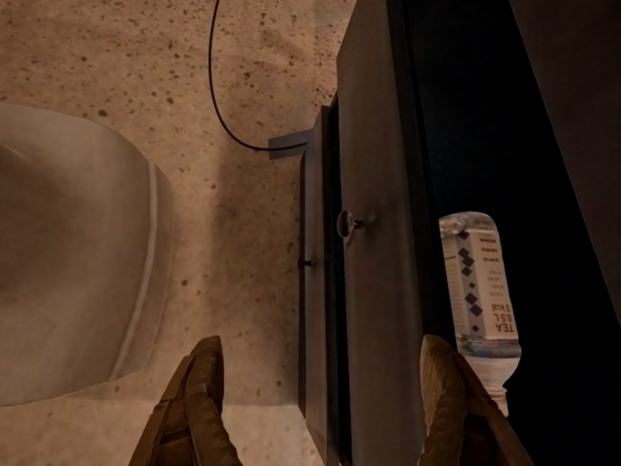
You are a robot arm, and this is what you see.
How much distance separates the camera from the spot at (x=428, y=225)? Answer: 0.200 meters
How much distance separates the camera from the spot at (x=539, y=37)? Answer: 0.114 meters
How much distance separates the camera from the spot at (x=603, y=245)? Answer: 0.089 meters
